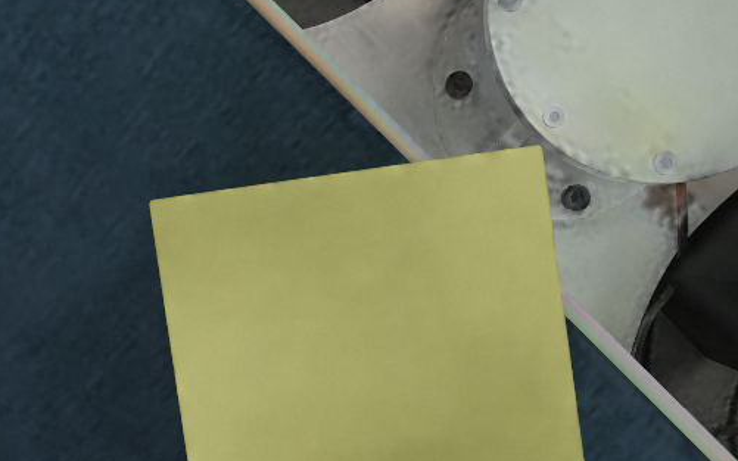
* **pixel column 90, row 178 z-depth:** 0.230 m.
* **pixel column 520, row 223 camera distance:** 0.159 m.
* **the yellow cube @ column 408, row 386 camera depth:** 0.160 m.
